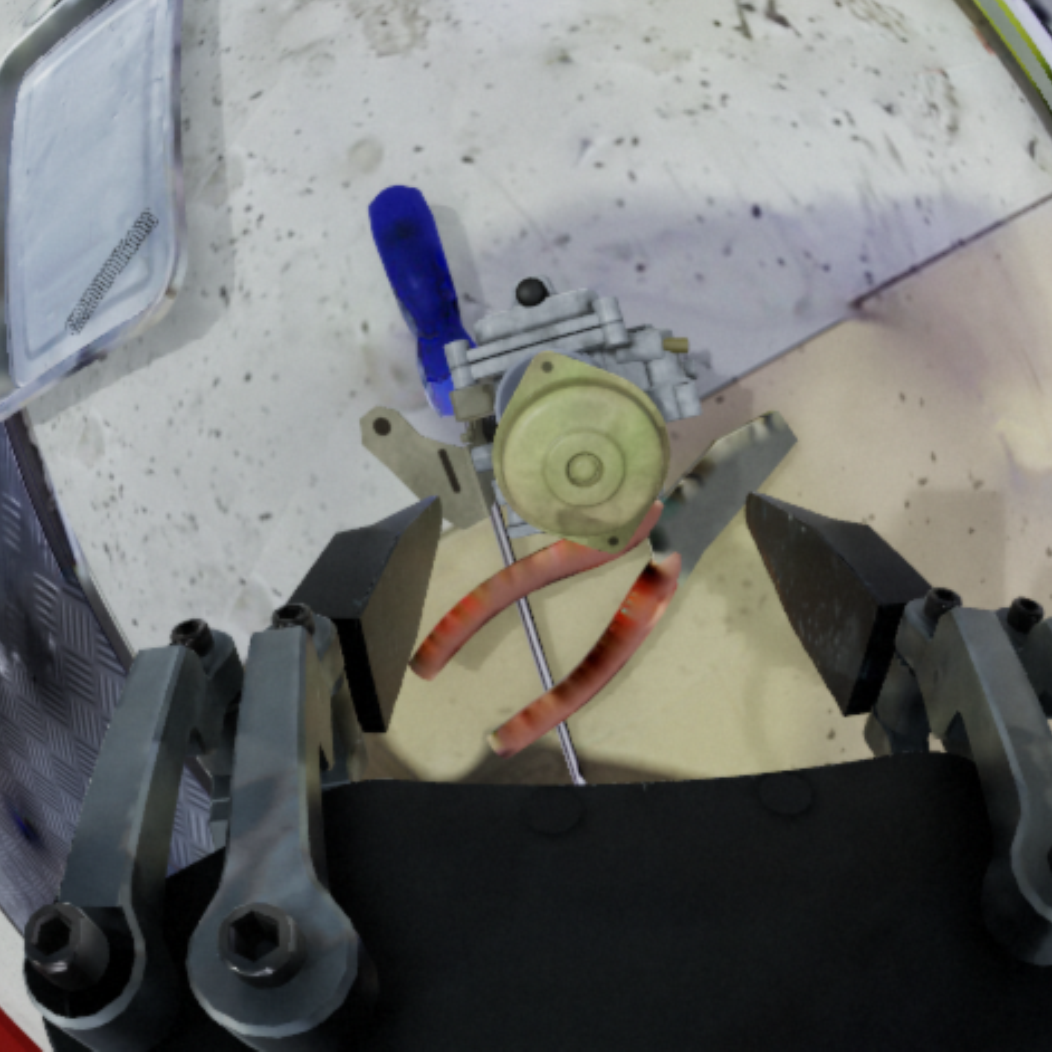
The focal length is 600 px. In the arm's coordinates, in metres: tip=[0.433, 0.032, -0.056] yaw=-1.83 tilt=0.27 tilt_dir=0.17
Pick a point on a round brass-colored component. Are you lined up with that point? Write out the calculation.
Round brass-colored component: at (606, 450)
Going straight down, the gripper lands at: (600, 484)
Gap right in the picture ≈ 0.002 m
Gap up in the picture ≈ 0.010 m
Picture right, in the arm's axes = (cos(yaw), sin(yaw)) = (cos(-1.83), sin(-1.83)) = (-0.256, -0.967)
Picture up, in the arm's axes = (-sin(yaw), cos(yaw)) = (0.967, -0.256)
Move = gap right × picture right + gap up × picture up = 0.002 × (-0.256, -0.967) + 0.010 × (0.967, -0.256) = (0.009, -0.004) m
Target = tip + move = (0.433, 0.032) + (0.009, -0.004) = (0.442, 0.028) m
Distance to move = √(0.009² + (-0.004)²) = 0.010 m
Lined up (within 0.02 m)? 0.010 < 0.02, so yes
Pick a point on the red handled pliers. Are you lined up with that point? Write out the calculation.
Red handled pliers: at (704, 481)
Going straight down, the gripper lands at: (600, 484)
Gap right in the picture ≈ 0.039 m
Gap up in the picture ≈ -0.006 m
Picture right, in the arm's axes = (cos(yaw), sin(yaw)) = (cos(-1.83), sin(-1.83)) = (-0.256, -0.967)
Picture up, in the arm's axes = (-sin(yaw), cos(yaw)) = (0.967, -0.256)
Move = gap right × picture right + gap up × picture up = 0.039 × (-0.256, -0.967) + (-0.006) × (0.967, -0.256) = (-0.016, -0.036) m
Target = tip + move = (0.433, 0.032) + (-0.016, -0.036) = (0.417, -0.004) m
Distance to move = √((-0.016)² + (-0.036)²) = 0.039 m
Lined up (within 0.02 m)? 0.039 ≥ 0.02, so no
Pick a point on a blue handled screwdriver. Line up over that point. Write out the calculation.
Blue handled screwdriver: at (412, 251)
Going straight down, the gripper lands at: (600, 484)
Gap right in the picture ≈ -0.074 m
Gap up in the picture ≈ 0.086 m
Picture right, in the arm's axes = (cos(yaw), sin(yaw)) = (cos(-1.83), sin(-1.83)) = (-0.256, -0.967)
Picture up, in the arm's axes = (-sin(yaw), cos(yaw)) = (0.967, -0.256)
Move = gap right × picture right + gap up × picture up = -0.074 × (-0.256, -0.967) + 0.086 × (0.967, -0.256) = (0.102, 0.050) m
Target = tip + move = (0.433, 0.032) + (0.102, 0.050) = (0.535, 0.082) m
Distance to move = √(0.102² + 0.050²) = 0.114 m
Lined up to begin with (within 0.02 m)? 0.114 ≥ 0.02, so no
